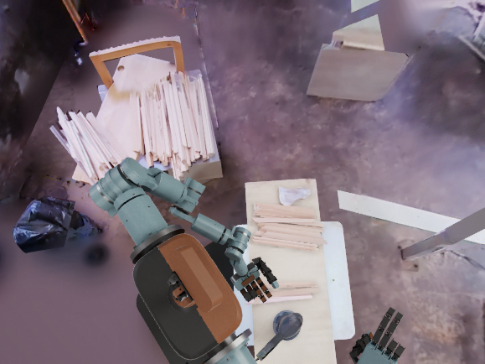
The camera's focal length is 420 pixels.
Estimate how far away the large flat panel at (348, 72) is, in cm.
237.7
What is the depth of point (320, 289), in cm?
182.5
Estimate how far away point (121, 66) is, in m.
2.07
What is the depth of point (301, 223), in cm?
190.4
